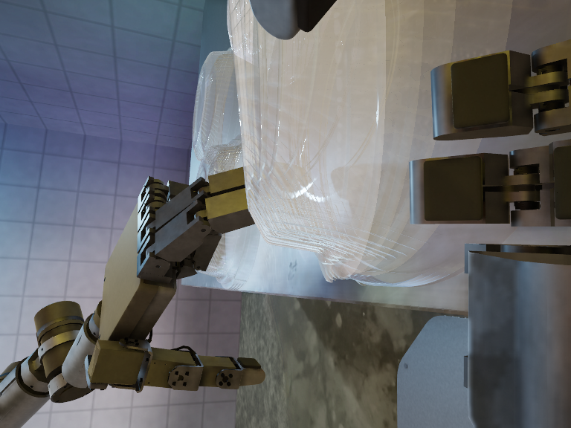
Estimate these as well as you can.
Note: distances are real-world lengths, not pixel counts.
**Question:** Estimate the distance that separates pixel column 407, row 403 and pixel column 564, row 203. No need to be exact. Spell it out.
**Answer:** ninety centimetres

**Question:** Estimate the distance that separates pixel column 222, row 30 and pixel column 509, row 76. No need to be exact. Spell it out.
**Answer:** one hundred five centimetres

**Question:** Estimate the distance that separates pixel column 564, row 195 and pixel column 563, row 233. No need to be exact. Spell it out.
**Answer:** six centimetres

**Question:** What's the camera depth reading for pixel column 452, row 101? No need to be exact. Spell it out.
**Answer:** thirteen centimetres

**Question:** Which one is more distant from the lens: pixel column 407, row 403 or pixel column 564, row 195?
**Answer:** pixel column 407, row 403

